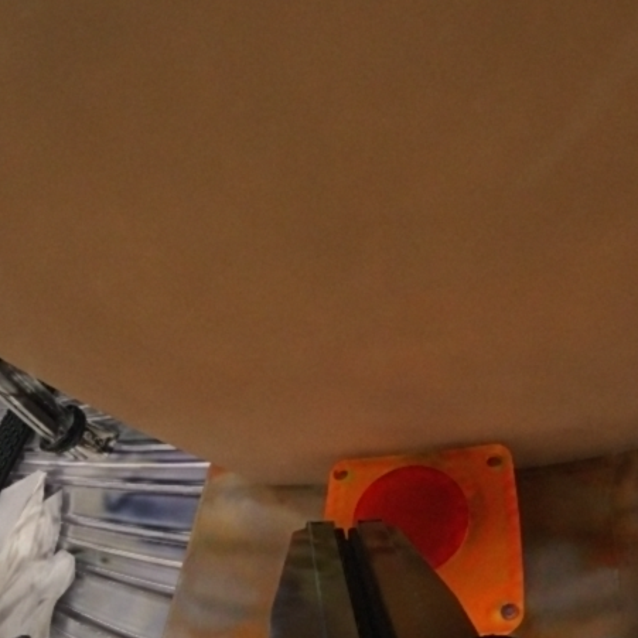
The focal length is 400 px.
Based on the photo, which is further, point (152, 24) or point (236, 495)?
point (236, 495)

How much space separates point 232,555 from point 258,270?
0.680 feet

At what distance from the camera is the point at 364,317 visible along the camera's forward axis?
7.8 centimetres

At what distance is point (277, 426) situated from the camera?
13.6 centimetres

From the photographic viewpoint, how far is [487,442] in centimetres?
14.6

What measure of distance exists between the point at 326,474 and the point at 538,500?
117 millimetres

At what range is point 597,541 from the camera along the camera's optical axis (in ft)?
0.459

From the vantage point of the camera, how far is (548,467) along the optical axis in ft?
0.594

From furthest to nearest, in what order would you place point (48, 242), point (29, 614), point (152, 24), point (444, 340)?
point (29, 614), point (444, 340), point (48, 242), point (152, 24)

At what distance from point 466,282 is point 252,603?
8.09 inches

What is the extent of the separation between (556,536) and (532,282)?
0.533ft

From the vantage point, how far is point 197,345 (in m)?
0.089

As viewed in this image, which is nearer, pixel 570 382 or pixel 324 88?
pixel 324 88

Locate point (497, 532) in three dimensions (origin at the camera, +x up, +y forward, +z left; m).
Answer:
(-0.074, 0.118, -0.066)

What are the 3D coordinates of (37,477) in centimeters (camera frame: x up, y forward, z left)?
(-15.7, 30.9, 29.0)

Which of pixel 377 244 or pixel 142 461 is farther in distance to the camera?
pixel 142 461

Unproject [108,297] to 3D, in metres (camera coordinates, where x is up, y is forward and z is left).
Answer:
(0.005, 0.073, 0.043)

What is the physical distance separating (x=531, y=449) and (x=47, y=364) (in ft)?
0.636

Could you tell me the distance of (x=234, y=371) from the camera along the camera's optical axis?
10.0cm

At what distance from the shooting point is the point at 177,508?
24.5 cm

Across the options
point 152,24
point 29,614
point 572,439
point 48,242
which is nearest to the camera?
point 152,24

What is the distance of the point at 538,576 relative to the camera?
0.141 meters

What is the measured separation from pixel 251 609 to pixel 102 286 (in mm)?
196
